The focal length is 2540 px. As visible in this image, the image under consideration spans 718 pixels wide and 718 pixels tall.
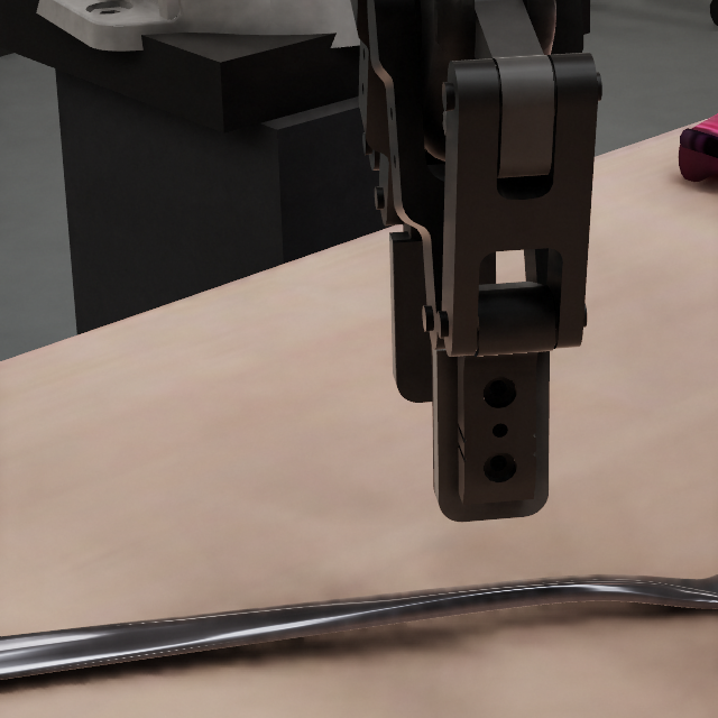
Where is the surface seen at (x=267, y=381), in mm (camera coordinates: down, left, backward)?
(6, 24, -659)

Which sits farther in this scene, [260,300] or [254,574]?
[260,300]

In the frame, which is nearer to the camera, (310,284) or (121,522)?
(121,522)

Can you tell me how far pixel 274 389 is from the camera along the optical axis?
2.146 feet

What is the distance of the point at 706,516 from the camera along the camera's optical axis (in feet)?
1.905

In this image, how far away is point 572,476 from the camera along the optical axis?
602 mm

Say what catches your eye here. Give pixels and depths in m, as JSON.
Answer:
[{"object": "silver ladle", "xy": [202, 629], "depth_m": 0.525}]

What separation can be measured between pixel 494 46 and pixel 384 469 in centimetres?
18.9

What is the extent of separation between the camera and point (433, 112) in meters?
0.472

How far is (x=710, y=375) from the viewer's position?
654 mm

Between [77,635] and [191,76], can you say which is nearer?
[77,635]

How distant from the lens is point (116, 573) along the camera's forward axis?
22.22 inches

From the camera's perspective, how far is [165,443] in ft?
2.054

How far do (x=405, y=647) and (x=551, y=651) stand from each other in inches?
1.20

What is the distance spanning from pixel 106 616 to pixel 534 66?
0.583ft

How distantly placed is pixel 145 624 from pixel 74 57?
428 mm

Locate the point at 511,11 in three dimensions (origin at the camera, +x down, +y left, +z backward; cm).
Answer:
(-6.2, -2.7, -45.0)

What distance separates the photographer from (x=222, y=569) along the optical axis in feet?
1.853
